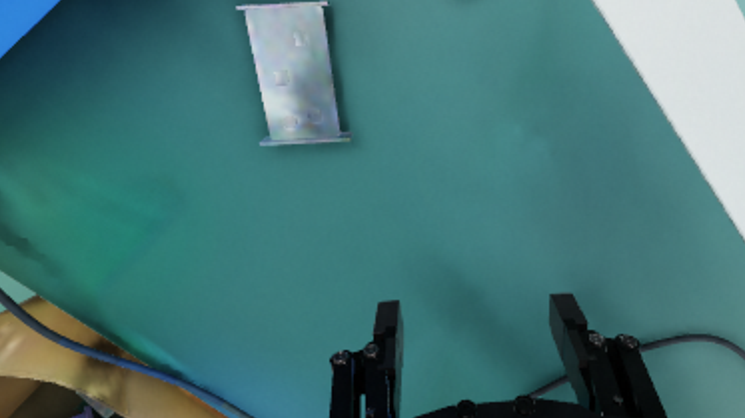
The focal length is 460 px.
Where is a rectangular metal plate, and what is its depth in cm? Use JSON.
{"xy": [292, 103], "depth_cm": 22.2}
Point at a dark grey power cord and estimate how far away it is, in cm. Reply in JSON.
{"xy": [44, 331], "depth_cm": 25.1}
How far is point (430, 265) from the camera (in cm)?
27.5
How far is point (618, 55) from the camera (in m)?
0.224
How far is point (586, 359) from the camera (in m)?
0.144
